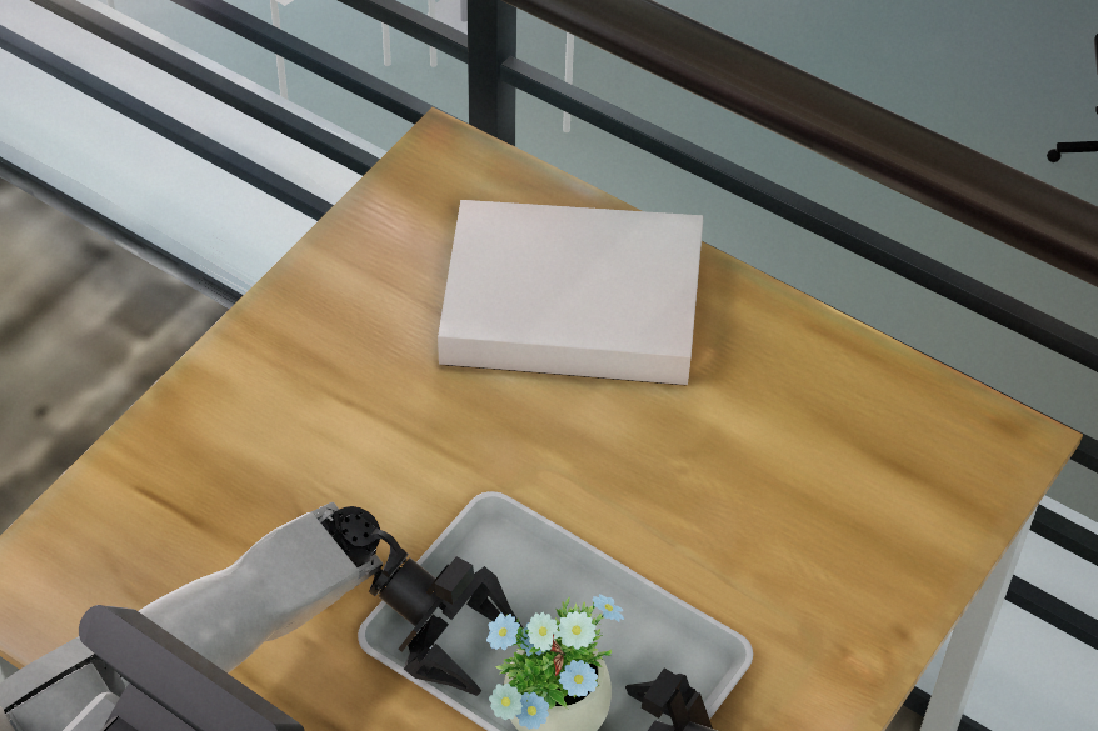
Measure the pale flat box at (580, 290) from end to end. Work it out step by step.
Physical span ≈ 31.9 cm
Edge pixels: (447, 279), (696, 300)
Apparent span = sqrt((696 - 447)^2 + (300 - 279)^2) = 250 px
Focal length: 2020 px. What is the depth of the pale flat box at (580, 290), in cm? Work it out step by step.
Distance = focal length * physical span / apparent span = 2020 * 31.9 / 250 = 257.8 cm
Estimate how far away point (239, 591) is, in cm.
210.8
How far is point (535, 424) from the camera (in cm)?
252.9
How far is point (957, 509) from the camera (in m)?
2.438
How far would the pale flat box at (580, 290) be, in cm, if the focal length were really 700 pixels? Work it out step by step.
Distance = focal length * physical span / apparent span = 700 * 31.9 / 250 = 89.3 cm
